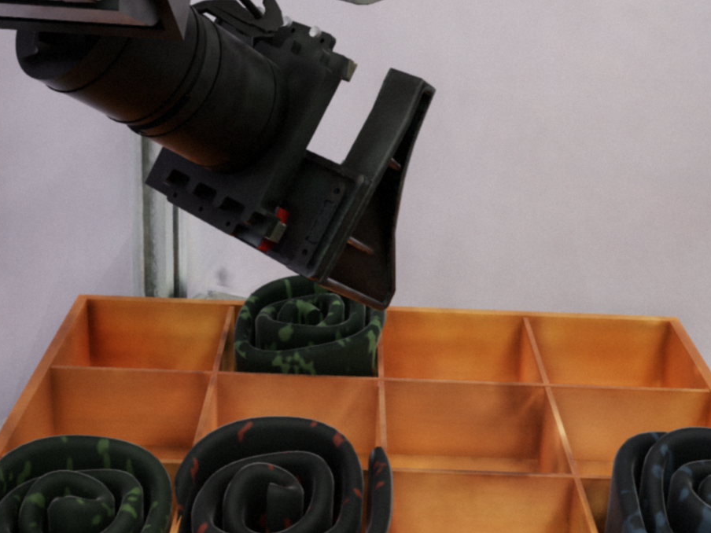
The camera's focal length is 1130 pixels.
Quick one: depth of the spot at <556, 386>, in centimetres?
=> 57.8 cm or so.
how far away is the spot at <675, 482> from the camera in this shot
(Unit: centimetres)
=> Around 45.7 cm.
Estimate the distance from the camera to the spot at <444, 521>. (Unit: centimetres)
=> Roughly 50.9 cm from the viewpoint.
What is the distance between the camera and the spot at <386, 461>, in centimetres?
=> About 48.1 cm from the camera.
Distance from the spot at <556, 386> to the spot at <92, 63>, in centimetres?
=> Straight line: 28.9 cm.
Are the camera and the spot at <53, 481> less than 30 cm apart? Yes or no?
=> No.
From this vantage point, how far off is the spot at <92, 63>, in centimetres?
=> Roughly 41.9 cm from the viewpoint.
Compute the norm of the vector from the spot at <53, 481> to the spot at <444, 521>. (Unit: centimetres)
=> Roughly 17.1 cm in a straight line.
